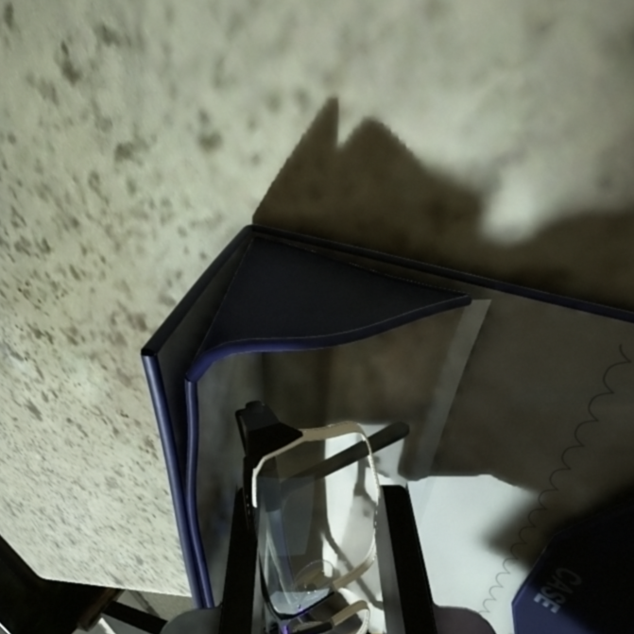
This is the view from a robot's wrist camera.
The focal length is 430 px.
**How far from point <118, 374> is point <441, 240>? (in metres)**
About 0.151 m

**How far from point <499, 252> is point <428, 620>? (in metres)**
About 0.075 m

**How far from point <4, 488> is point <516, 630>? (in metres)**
About 0.418 m

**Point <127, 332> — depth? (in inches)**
About 6.6 in

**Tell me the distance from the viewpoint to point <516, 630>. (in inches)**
About 5.3 in

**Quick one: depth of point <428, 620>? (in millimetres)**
About 83 mm

